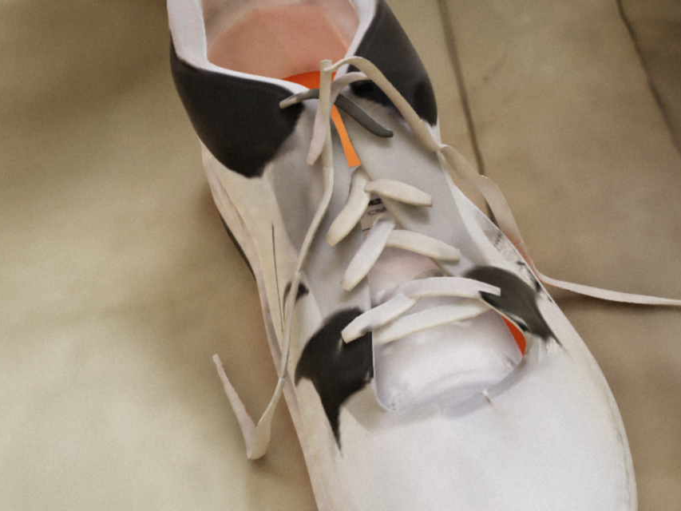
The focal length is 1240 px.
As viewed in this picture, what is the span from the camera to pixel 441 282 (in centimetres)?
39.0

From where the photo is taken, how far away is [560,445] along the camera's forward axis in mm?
362

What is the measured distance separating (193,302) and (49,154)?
0.125m

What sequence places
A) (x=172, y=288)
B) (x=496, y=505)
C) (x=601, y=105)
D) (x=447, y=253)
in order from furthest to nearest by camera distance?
(x=601, y=105), (x=172, y=288), (x=447, y=253), (x=496, y=505)

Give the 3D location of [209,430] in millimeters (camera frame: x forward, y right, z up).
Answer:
(466, -49, -66)

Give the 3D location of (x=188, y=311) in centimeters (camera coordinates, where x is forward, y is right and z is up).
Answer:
(50.6, -6.2, -2.3)

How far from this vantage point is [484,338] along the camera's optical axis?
0.394 metres

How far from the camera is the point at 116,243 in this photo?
21.19 inches

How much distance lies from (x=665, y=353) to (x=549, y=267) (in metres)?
0.060

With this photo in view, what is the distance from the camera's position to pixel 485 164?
1.770 feet

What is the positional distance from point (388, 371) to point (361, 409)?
0.055ft

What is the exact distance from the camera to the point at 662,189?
515 mm

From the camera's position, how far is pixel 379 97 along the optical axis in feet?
1.373

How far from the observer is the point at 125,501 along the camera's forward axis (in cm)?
45.0

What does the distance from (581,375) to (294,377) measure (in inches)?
3.78

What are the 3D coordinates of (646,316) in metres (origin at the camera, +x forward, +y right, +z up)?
(0.473, 0.117, -0.023)

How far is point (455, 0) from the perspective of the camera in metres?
0.619

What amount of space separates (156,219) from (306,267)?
152 mm

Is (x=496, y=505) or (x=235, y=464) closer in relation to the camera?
(x=496, y=505)

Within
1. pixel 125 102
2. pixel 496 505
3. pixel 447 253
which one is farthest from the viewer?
pixel 125 102

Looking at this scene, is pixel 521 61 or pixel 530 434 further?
pixel 521 61

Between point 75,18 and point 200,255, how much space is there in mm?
194

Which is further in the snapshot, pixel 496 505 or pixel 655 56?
pixel 655 56
